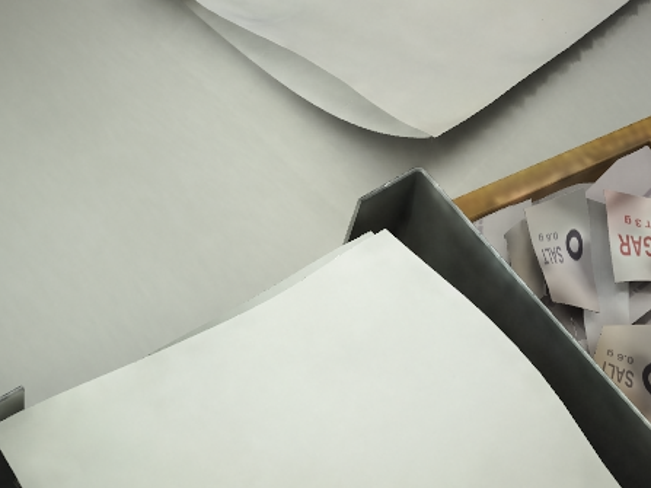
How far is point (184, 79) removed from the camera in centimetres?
56.4

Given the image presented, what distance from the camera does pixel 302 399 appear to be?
15.21 inches

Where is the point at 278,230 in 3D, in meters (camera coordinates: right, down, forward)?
(-0.015, -0.004, 0.538)

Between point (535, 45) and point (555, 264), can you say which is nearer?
point (555, 264)

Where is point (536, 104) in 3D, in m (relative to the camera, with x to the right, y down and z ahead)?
(0.074, -0.049, 0.584)

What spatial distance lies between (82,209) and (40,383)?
0.210 feet

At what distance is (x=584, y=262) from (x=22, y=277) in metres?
0.172

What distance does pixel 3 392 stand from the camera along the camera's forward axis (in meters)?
0.491

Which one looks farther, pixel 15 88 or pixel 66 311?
pixel 15 88

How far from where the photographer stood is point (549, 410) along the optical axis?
39.5 centimetres

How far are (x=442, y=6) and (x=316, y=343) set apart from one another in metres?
0.218

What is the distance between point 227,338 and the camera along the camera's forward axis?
394mm

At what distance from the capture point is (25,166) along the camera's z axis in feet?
1.754

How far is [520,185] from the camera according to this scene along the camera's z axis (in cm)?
48.6

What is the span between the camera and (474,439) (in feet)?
1.269

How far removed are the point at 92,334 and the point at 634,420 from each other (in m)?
0.183

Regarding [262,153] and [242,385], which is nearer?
[242,385]
